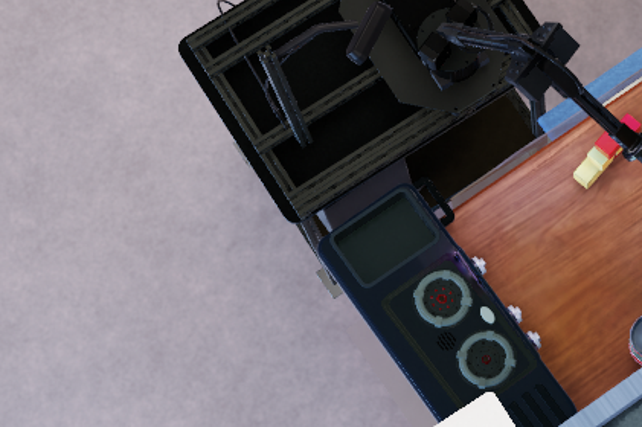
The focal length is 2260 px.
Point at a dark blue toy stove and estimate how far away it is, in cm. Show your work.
Position in the image: (395, 237)
Edges: (395, 363), (495, 293)
Size in pixels = √((495 - 395)² + (363 - 293)²) = 122 px
Real size ≈ 18.2 cm
Depth = focal length · real size / size in pixels = 2260 · 18.2 / 122 = 337.1 cm
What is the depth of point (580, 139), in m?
3.459
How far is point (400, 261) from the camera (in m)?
3.410
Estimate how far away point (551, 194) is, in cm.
343.8
